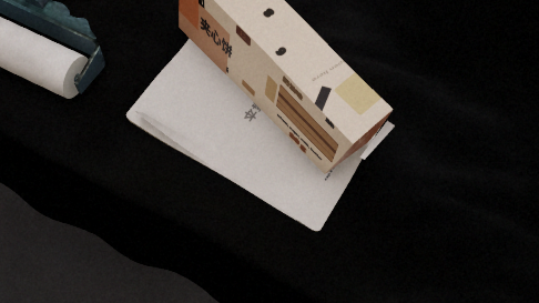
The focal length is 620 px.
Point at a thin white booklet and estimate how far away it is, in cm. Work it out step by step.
Location: (223, 117)
Edges: (159, 72), (349, 183)
Span in pixels = sqrt((349 - 159)**2 + (183 - 72)**2) = 220 px
Actual span ~ 20.9 cm
Distance from the camera = focal length * actual span / span in pixels = 620 * 20.9 / 220 = 58.9 cm
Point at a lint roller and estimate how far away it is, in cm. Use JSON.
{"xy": [2, 51], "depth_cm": 55.7}
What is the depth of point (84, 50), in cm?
59.3
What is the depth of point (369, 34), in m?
0.63
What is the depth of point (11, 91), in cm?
58.1
